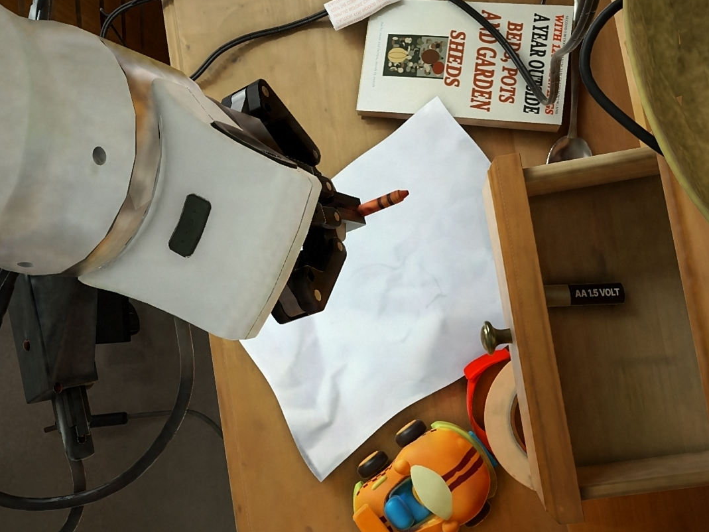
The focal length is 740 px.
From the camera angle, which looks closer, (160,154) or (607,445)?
(160,154)

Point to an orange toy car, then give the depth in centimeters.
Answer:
[451, 471], 58.7 centimeters

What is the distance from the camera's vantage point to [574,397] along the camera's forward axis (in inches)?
18.85

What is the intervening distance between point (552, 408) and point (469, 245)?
261mm

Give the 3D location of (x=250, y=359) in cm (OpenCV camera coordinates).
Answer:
(-9.5, 8.5, 67.1)

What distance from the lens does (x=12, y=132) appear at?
0.646 feet

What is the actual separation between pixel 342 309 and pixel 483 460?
0.580 ft

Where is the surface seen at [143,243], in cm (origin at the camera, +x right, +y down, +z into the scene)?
(-7.3, -0.8, 25.2)

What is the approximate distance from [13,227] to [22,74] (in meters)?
0.045

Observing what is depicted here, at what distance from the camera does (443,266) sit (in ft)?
2.152

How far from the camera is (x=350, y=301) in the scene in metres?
0.660

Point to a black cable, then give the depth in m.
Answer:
(352, 10), 0.664 m

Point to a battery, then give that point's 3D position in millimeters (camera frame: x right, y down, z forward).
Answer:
[595,292], at (153, 17, 469)

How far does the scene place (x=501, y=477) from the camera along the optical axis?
638 millimetres

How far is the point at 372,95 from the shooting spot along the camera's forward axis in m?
0.660

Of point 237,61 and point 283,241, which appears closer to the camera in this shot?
point 283,241

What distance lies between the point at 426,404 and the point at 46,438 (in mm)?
1063

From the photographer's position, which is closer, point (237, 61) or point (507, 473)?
point (507, 473)

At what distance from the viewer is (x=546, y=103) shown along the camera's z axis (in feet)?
1.866

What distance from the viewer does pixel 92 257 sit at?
24.7cm

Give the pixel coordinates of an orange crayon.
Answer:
(370,206)
